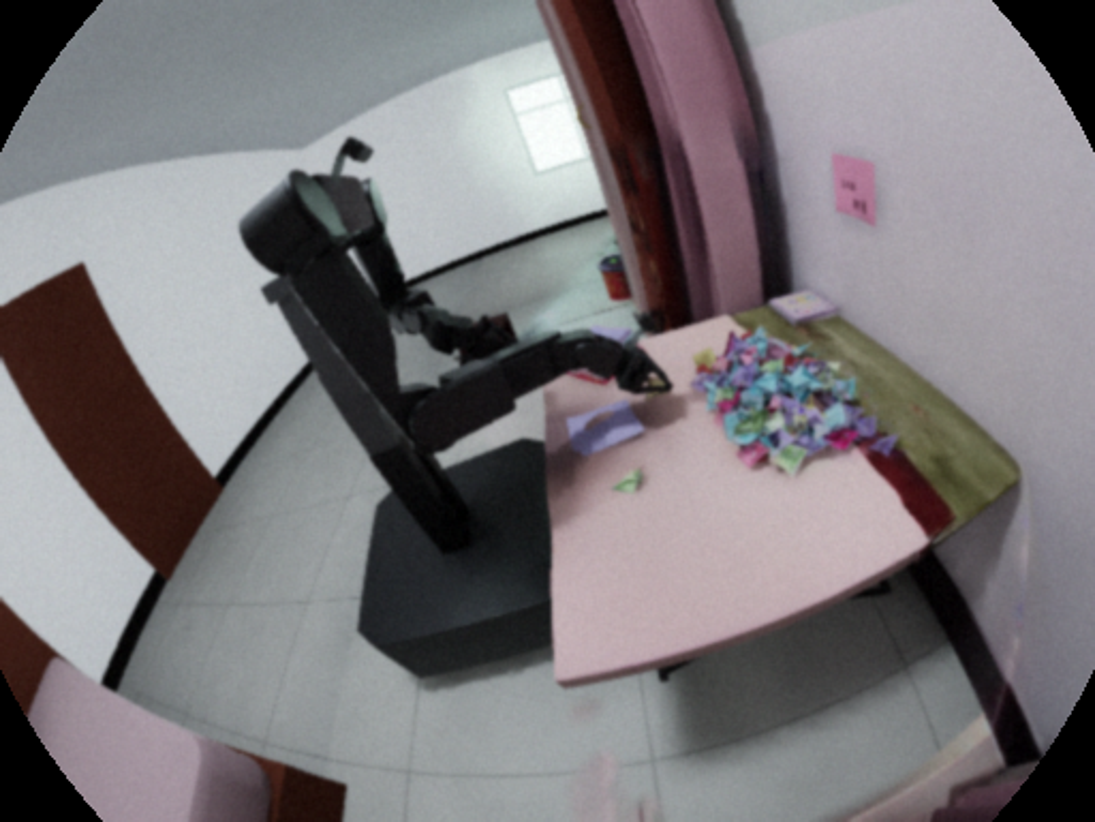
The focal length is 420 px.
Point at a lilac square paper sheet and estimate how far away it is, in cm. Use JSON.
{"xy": [606, 431], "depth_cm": 82.3}
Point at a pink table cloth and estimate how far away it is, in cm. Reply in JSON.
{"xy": [651, 606], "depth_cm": 49.5}
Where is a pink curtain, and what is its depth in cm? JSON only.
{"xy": [734, 185], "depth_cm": 88.6}
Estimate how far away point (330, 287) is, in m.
0.49
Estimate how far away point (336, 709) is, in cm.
92.9
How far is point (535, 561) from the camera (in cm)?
91.5
